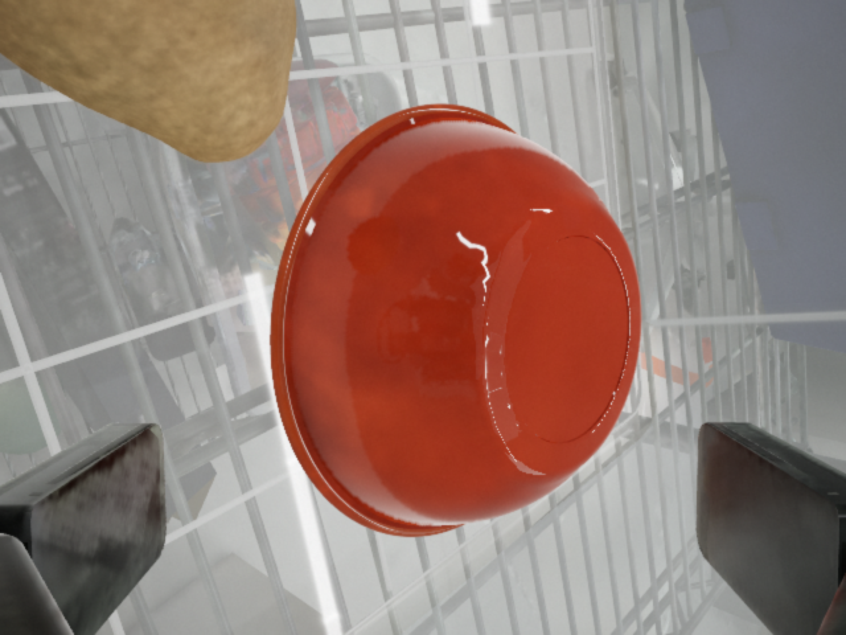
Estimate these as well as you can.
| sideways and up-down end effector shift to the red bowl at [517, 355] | right 1.0 inches / up 0.2 inches |
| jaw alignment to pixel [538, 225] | right 1.3 inches / up 1.7 inches |
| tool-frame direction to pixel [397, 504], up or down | down |
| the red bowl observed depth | 7.7 inches |
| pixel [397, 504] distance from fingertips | 3.9 inches |
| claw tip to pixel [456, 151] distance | 4.5 inches |
